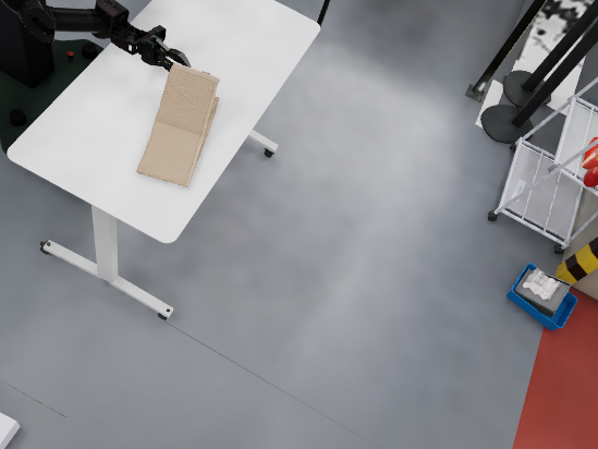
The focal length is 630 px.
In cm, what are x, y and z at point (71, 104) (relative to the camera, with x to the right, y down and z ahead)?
(-75.3, -39.8, 206.4)

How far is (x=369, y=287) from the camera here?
291.8 centimetres

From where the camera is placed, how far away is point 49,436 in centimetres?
226.0

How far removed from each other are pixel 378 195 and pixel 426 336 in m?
0.75

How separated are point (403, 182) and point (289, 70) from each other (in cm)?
113.9

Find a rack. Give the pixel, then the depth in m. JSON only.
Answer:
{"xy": [541, 180], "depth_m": 2.968}

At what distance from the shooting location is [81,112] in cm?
205.6

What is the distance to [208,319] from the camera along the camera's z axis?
2640 millimetres

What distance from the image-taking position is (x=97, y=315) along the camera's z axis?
252.9cm

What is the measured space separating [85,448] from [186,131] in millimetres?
1220

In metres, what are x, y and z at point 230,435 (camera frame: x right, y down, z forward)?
(-0.267, 0.822, 2.426)

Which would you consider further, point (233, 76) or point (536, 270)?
point (536, 270)

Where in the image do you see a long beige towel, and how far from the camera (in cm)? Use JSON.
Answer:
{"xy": [180, 107], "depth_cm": 206.4}

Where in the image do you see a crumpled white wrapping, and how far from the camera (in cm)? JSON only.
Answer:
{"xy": [534, 280], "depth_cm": 307.7}

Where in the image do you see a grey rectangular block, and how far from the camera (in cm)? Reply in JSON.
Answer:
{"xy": [549, 306], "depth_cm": 298.1}

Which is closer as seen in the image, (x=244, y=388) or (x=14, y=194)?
(x=244, y=388)

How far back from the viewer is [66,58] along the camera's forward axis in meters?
2.74

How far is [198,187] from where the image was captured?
201.9cm

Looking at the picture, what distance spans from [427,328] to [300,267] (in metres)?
0.65

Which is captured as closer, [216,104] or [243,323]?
[216,104]

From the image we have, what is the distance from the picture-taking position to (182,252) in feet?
9.08
